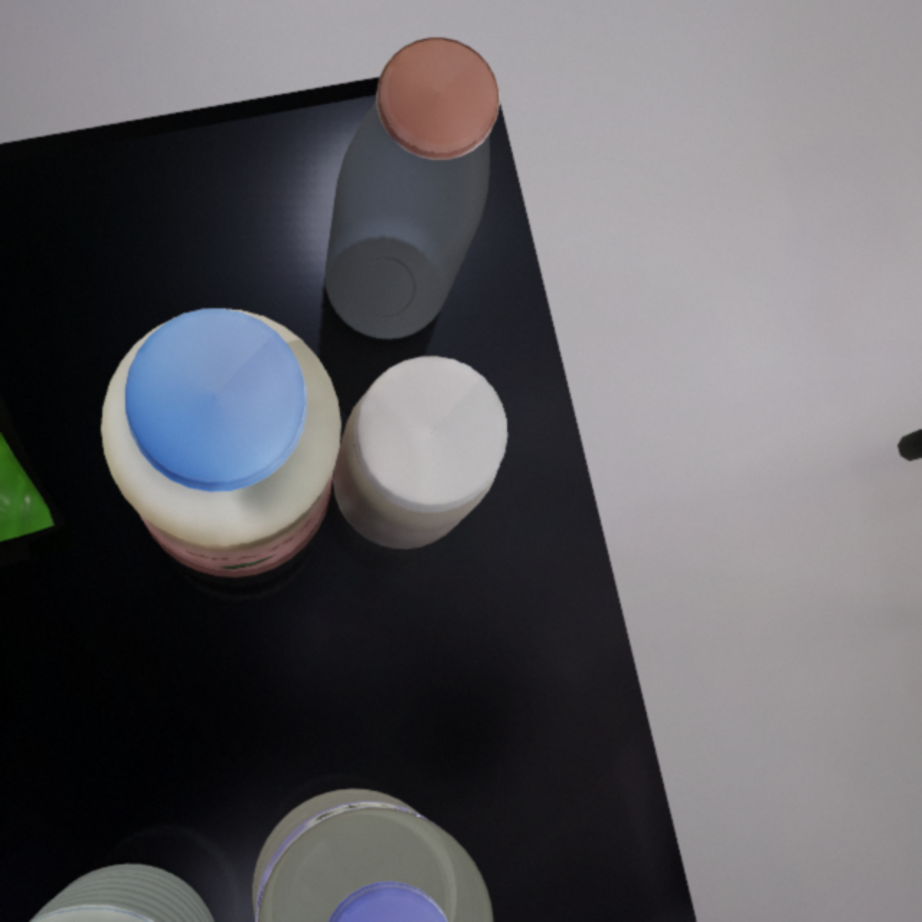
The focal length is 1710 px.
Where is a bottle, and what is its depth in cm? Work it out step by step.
Pixel: (399, 283)
Endpoints: (340, 170), (483, 206)
Span in the image = √((483 − 340)² + (206 − 170)²) = 147 px
Real span ≈ 4.1 cm
Distance from the camera = focal length × real span ÷ span in the image = 1710 × 4.1 ÷ 147 = 47.7 cm
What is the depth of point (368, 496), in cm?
50.1
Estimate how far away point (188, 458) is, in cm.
42.0
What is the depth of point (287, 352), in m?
0.43
